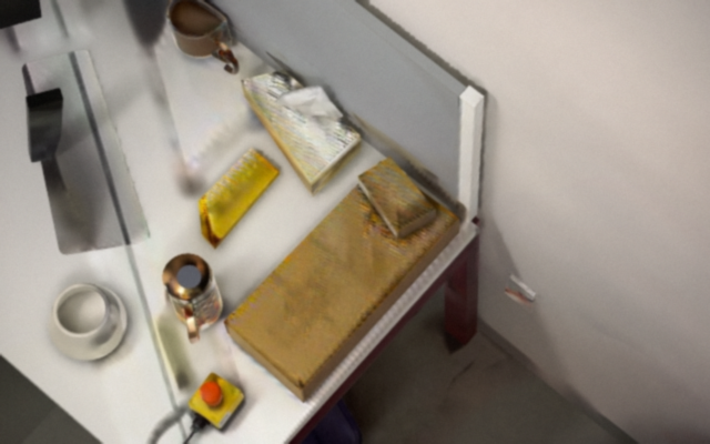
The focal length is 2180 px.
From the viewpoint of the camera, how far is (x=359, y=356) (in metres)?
4.00

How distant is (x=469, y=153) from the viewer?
3.75 meters

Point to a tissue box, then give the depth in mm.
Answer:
(323,149), 4062 mm

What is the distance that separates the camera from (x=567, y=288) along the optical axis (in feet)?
13.43

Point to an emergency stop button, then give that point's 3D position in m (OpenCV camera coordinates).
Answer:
(213, 409), at (-0.254, 0.336, 3.912)

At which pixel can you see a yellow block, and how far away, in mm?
[249,182], 4105 mm

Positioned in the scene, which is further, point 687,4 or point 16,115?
point 16,115

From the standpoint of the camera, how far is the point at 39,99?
12.894 feet

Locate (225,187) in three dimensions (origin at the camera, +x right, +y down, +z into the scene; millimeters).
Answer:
(-244, -66, 4104)

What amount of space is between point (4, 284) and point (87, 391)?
0.872 feet

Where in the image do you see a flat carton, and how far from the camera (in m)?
[338,282], 3.965 m

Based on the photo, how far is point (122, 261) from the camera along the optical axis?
4083mm

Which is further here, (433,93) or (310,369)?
(310,369)

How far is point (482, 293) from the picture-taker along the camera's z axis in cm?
454.5

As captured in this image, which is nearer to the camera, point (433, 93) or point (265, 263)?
point (433, 93)

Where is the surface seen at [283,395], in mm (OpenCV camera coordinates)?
(-131, 317, 3977)

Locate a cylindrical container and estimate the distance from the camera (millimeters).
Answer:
[203,310], 3950 millimeters

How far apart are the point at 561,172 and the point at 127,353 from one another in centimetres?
92.2

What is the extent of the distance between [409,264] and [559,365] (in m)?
0.70

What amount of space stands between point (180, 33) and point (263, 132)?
24.6 cm

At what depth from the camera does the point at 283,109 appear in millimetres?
4094

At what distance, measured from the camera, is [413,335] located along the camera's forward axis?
478.6 cm

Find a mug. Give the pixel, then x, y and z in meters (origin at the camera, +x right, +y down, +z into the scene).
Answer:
[185,19], at (-0.324, -0.388, 4.165)
